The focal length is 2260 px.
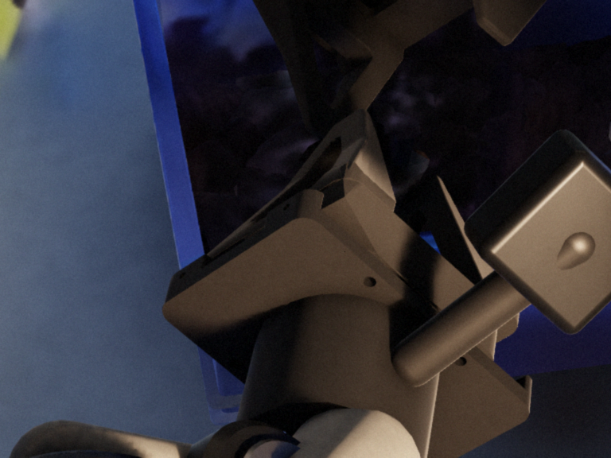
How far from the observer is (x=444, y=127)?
77.85 inches

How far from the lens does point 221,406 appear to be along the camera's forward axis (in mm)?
1787

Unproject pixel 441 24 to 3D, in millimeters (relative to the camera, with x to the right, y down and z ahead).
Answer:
(51, -78, 859)

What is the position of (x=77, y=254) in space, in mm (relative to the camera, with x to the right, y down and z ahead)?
(-195, 21, 1942)

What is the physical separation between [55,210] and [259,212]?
1.274 metres

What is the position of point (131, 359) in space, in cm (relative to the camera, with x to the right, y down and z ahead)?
(-14.2, 10.7, 185.7)

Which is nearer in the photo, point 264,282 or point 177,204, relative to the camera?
point 264,282

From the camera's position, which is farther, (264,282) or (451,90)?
(451,90)

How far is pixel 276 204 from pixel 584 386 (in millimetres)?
1141

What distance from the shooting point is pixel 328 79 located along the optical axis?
203.9cm

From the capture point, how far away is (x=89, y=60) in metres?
2.123

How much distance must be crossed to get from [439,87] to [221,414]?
39.2 centimetres

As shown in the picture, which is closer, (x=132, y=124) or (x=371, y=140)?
(x=371, y=140)

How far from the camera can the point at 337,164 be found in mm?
693

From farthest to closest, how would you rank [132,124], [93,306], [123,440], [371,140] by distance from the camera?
[132,124] > [93,306] > [371,140] > [123,440]

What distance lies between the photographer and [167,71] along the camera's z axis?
5.970 ft

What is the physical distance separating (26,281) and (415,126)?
14.27 inches

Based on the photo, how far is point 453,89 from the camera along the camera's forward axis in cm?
201.8

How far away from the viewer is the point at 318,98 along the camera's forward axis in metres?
0.811

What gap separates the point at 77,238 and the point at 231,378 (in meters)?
0.249

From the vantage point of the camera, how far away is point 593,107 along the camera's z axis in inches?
78.71

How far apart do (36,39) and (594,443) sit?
69.3cm

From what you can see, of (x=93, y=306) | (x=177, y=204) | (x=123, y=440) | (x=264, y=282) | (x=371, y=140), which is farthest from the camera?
(x=93, y=306)
